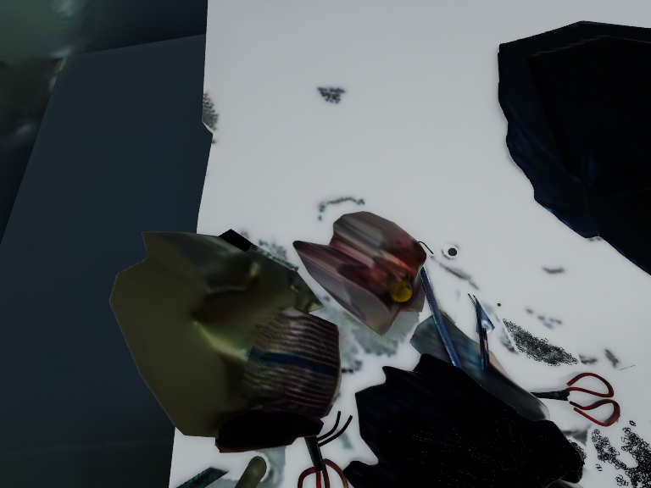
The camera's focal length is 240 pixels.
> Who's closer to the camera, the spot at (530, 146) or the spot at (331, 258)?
In the comparison between the spot at (530, 146) and the spot at (331, 258), the closer to the camera is the spot at (331, 258).
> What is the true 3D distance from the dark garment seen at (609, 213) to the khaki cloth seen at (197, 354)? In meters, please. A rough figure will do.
The khaki cloth seen at (197, 354) lies at a distance from the dark garment seen at (609, 213) of about 1.10 m.
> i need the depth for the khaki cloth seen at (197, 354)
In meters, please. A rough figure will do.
The distance from the camera to the khaki cloth seen at (197, 354) is 0.57 m.
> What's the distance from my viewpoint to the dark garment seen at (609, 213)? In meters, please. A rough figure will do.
The dark garment seen at (609, 213) sits 0.64 m from the camera.
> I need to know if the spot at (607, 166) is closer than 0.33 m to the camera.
no
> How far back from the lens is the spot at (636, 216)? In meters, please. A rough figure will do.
The camera is separated from the spot at (636, 216) by 0.63 m.
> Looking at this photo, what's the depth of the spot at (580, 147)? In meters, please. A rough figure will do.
The spot at (580, 147) sits 0.66 m from the camera.
